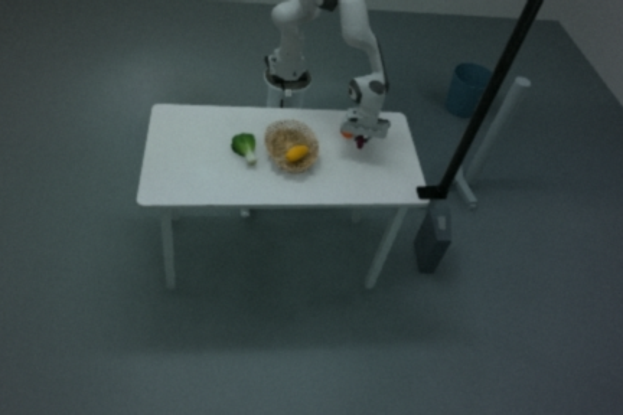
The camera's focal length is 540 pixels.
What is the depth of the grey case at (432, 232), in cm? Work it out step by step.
Actual size: about 35.6 cm
Opposite edges: (432, 209), (432, 273)
Apparent size = 273 - 209 = 64 px
Depth = focal length * actual size / apparent size = 540 * 35.6 / 64 = 300.4 cm
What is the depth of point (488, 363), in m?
2.641
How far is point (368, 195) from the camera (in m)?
2.259
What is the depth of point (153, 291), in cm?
271.7
